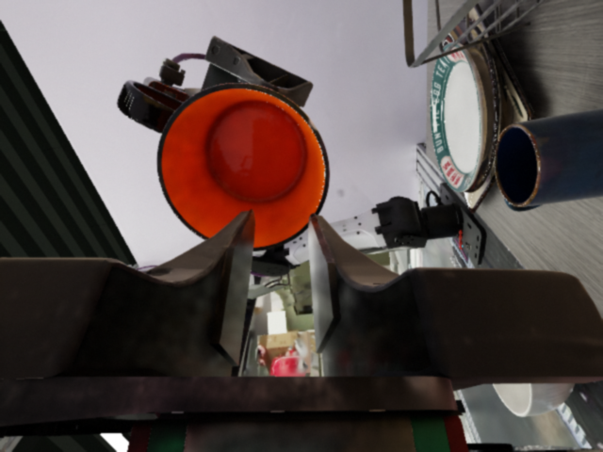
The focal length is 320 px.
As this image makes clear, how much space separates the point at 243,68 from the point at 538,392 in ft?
1.278

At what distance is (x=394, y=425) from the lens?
0.029 meters

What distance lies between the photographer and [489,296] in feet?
0.120

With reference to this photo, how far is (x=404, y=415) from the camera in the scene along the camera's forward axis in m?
0.030

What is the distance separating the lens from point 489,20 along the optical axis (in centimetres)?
40.7

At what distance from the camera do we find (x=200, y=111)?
0.587 feet

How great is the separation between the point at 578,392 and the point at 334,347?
1.261ft

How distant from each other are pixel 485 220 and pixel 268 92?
1.520 feet

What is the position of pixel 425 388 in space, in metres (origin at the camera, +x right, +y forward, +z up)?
(0.012, 0.030, -0.015)

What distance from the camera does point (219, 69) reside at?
0.984 feet

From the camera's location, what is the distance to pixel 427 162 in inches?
30.80

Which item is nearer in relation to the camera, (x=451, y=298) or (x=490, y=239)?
(x=451, y=298)

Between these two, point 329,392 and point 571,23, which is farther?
point 571,23

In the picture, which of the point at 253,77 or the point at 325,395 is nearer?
the point at 325,395

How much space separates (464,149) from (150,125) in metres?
0.442

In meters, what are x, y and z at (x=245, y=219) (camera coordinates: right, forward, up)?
(-0.022, 0.127, 0.002)

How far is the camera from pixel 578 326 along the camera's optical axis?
3.5cm
